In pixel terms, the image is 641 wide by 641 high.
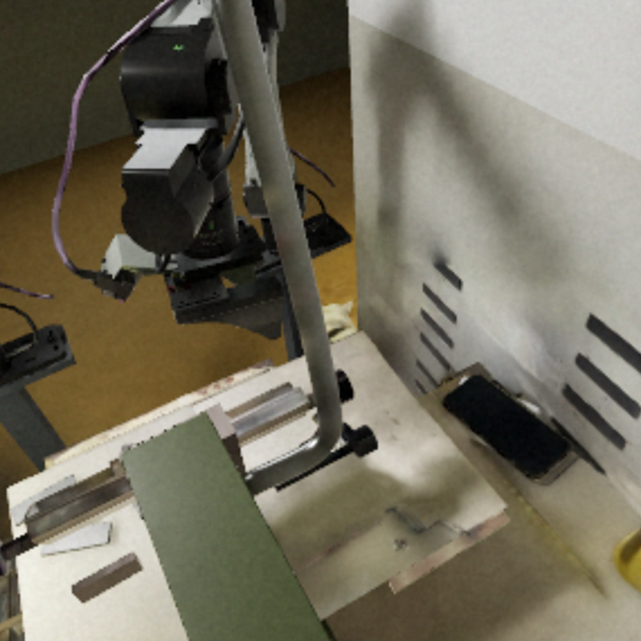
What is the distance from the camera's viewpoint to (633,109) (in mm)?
490

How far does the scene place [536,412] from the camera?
31.97 inches

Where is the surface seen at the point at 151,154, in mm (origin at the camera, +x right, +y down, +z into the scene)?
(-127, -127, 415)

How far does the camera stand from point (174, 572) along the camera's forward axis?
0.29m

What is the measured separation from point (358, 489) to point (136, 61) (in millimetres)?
473

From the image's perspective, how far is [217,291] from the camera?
20.33 inches

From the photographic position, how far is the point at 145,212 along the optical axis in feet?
1.36

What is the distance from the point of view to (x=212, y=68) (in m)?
0.42

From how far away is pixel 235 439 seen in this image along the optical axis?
402 mm

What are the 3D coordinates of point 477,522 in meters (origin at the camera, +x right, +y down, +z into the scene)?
(0.162, 0.206, 0.594)

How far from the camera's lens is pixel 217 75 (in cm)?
42.3

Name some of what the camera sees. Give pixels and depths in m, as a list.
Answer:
- long metal fixture [93,491]: 0.485 m

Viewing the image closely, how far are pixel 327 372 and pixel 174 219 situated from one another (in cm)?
17.5
